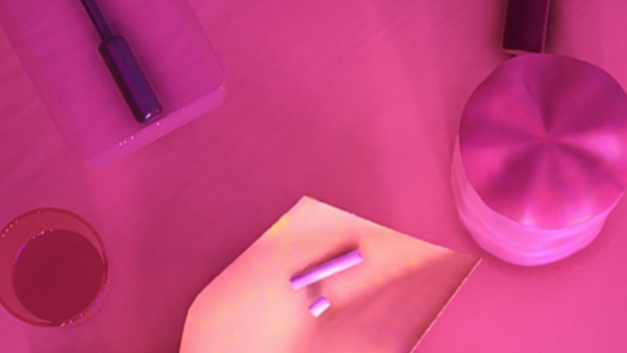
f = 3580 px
> Find the real distance, not the image one, between pixel 455,100 and the dark utensil @ 136,94.
Around 0.2 m
> Could you work out the distance between the tumbler @ 29,281 and the tall cylinder @ 552,177?
Around 0.4 m
> Quick one: depth of the tumbler @ 29,281?
Around 2.1 m
> Is the tall cylinder @ 552,177 less than 3 m away from where the picture was taken? Write 1 for yes and 0 for no.
1
> How far does pixel 473,213 lie from the point of view of this shot?
Around 2.0 m
